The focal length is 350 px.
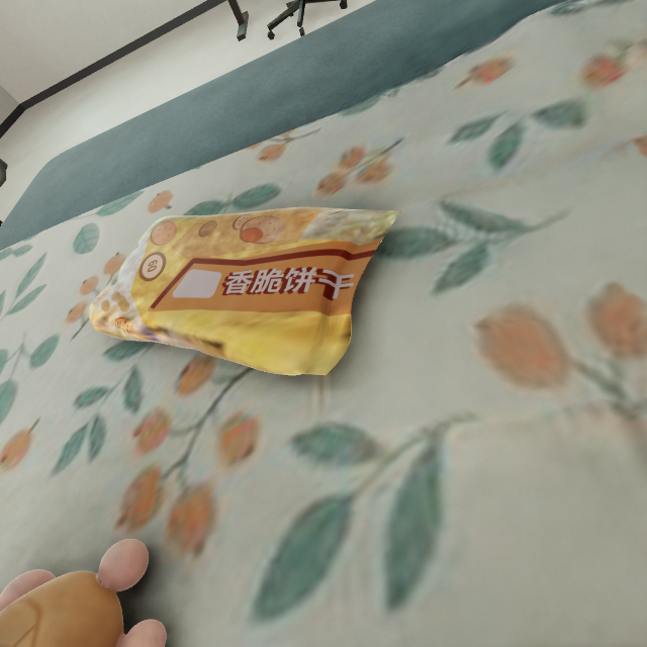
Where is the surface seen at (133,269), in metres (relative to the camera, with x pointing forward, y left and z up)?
(0.194, 0.106, 0.030)

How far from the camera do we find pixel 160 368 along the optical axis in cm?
17.4

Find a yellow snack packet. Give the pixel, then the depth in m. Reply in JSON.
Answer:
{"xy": [250, 282], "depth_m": 0.159}

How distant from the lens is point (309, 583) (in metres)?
0.104

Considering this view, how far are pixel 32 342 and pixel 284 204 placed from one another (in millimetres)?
188

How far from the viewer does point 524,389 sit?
112mm

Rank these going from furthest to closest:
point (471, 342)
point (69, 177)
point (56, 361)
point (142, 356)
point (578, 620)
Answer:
point (69, 177) → point (56, 361) → point (142, 356) → point (471, 342) → point (578, 620)

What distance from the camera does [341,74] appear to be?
283 millimetres

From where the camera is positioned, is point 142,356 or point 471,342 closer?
point 471,342

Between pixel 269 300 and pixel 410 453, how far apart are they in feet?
0.268

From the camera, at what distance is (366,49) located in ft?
0.959

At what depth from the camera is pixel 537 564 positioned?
0.089m

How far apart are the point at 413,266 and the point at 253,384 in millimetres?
87

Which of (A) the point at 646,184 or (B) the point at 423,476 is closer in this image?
(B) the point at 423,476

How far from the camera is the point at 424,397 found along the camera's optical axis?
4.78 inches

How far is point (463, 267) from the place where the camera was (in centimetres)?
14.4

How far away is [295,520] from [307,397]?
4.2cm

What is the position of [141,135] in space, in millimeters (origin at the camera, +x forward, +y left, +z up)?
(372, 196, 201)
